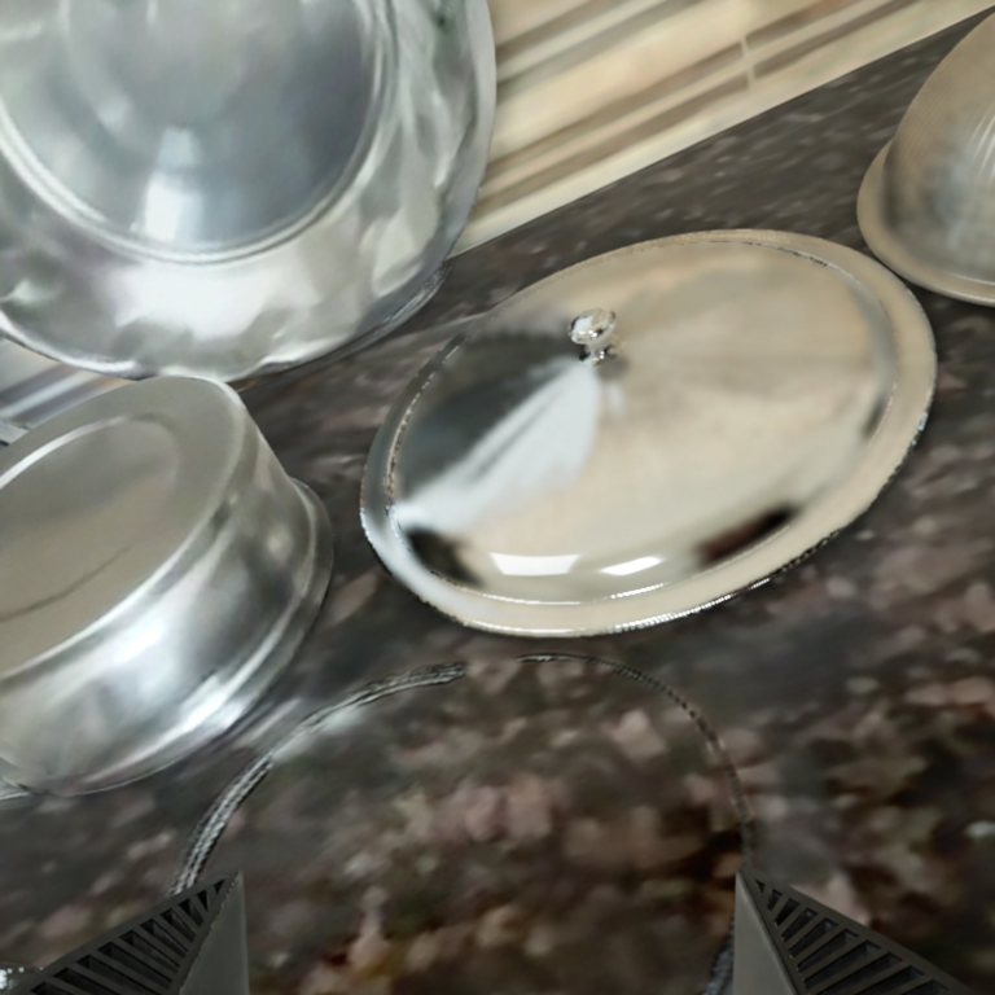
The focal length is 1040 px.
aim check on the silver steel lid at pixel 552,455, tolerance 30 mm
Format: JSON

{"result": false}

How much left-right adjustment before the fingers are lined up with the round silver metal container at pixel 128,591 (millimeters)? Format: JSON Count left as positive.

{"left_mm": 114}

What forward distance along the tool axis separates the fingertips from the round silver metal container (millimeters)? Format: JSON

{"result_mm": 154}

